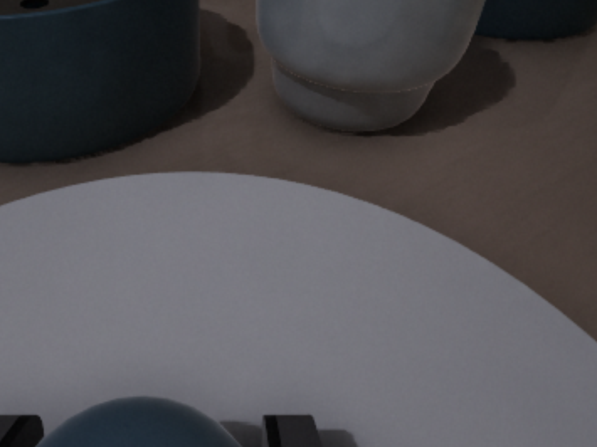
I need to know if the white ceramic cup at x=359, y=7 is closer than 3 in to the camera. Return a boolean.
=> false
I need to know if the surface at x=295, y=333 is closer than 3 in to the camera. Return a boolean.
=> false
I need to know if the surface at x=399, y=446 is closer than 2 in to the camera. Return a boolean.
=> false
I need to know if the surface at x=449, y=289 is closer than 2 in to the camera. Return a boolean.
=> false
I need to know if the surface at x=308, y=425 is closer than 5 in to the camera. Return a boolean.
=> true
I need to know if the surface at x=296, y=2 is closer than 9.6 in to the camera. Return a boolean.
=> true
